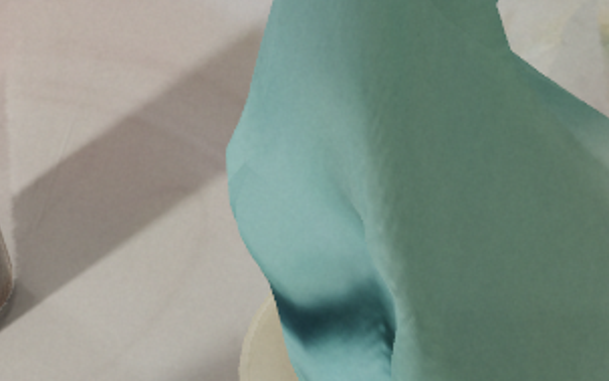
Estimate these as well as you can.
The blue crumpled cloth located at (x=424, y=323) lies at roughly 5.4in from the camera.
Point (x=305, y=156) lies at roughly 6.4in from the camera.
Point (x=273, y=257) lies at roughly 6.6in from the camera.
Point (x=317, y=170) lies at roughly 6.3in from the camera.
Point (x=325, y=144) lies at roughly 6.1in from the camera.
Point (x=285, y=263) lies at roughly 6.6in from the camera.
